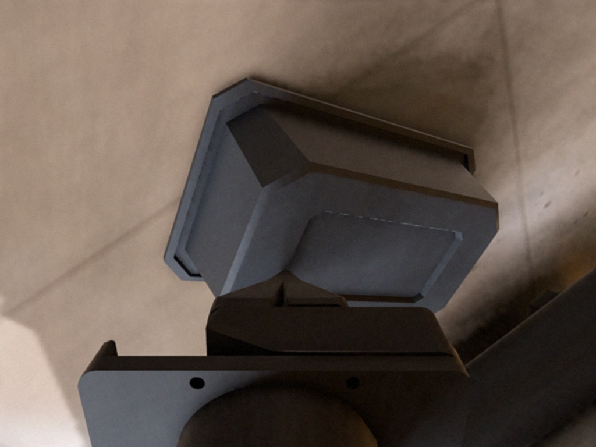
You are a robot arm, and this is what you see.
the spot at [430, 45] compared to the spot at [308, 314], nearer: The spot at [308, 314].
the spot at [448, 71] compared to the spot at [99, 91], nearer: The spot at [99, 91].
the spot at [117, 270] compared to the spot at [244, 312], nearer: The spot at [244, 312].
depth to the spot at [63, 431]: 12.1 inches.
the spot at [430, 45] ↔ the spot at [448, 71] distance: 0.9 inches.
